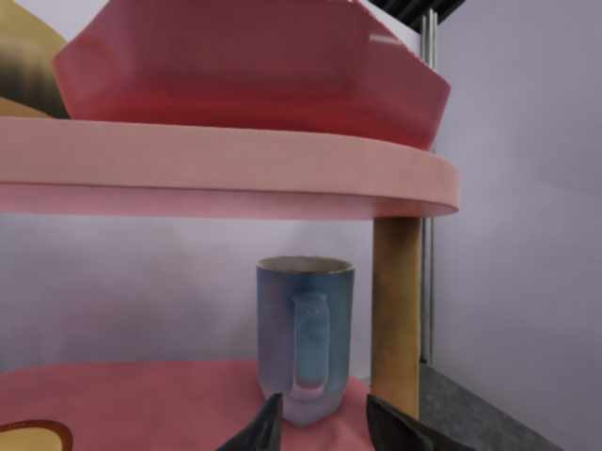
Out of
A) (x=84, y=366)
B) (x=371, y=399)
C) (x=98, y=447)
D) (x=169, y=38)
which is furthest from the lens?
(x=84, y=366)

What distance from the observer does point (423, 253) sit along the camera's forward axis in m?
0.57

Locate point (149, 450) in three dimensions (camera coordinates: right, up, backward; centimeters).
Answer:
(-9.6, -14.3, -13.1)

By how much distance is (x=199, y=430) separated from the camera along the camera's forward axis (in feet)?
0.47

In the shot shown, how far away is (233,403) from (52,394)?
0.15 m

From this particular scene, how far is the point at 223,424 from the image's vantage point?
0.15 metres

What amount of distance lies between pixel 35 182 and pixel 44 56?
0.13 meters

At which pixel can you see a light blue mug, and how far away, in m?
(318,325), 0.103 m

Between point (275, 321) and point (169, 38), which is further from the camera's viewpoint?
point (275, 321)

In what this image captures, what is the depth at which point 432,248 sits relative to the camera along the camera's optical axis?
55.8cm

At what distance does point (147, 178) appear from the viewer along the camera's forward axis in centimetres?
4.7

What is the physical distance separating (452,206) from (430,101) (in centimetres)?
3.7

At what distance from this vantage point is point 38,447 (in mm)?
87

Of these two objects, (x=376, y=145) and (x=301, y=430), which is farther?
(x=301, y=430)

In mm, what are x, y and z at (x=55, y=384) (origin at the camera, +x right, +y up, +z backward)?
(-218, -141, -182)

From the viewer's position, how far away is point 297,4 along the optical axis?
0.05m

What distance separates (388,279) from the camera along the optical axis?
13.1cm

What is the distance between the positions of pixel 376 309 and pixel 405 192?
0.11 metres
